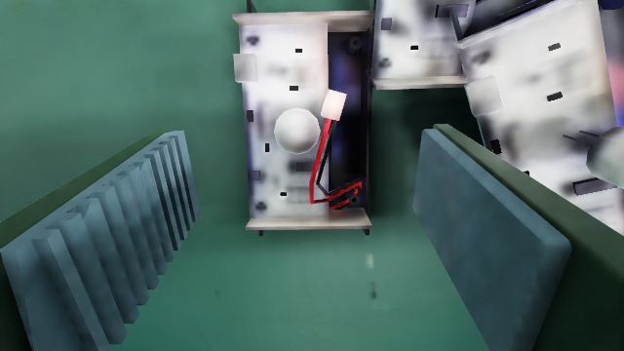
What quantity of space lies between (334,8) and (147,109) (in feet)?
0.290

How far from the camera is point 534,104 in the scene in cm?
8.3

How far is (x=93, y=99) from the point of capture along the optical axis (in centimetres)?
13.4

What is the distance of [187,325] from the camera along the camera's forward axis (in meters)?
0.155

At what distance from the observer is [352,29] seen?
0.368 ft

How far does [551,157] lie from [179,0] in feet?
0.461

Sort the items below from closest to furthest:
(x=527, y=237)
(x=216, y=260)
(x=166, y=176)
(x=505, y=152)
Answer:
(x=527, y=237) < (x=166, y=176) < (x=505, y=152) < (x=216, y=260)

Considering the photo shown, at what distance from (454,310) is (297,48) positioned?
0.137 metres

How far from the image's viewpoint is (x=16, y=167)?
141 mm

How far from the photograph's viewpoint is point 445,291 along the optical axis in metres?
0.149

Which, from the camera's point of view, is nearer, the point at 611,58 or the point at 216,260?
the point at 611,58

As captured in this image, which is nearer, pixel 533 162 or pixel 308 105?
pixel 533 162

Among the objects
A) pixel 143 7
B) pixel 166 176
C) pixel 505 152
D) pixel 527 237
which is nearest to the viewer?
pixel 527 237

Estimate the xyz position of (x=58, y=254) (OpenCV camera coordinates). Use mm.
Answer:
(-32, 10, 40)

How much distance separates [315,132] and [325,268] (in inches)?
3.32

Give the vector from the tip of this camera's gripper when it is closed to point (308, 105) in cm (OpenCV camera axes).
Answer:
(0.1, -2.3, 2.7)

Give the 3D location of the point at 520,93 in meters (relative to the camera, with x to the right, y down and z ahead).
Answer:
(0.055, -0.022, 0.083)

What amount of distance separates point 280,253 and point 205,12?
0.353 feet

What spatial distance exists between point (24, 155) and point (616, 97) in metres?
0.221

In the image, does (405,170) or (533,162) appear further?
(405,170)

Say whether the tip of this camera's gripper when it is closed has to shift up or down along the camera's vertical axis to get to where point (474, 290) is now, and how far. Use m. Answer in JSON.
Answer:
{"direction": "down", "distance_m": 0.020}

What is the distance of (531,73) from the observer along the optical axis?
8.1cm

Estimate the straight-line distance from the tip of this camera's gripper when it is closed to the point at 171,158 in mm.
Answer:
32

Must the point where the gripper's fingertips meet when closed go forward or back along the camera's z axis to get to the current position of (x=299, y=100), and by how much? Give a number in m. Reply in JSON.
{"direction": "forward", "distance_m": 0.026}

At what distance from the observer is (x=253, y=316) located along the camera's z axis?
0.503 feet

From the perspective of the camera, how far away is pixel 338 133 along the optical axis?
0.425ft

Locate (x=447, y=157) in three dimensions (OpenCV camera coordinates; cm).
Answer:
(2.7, -0.4, 6.3)
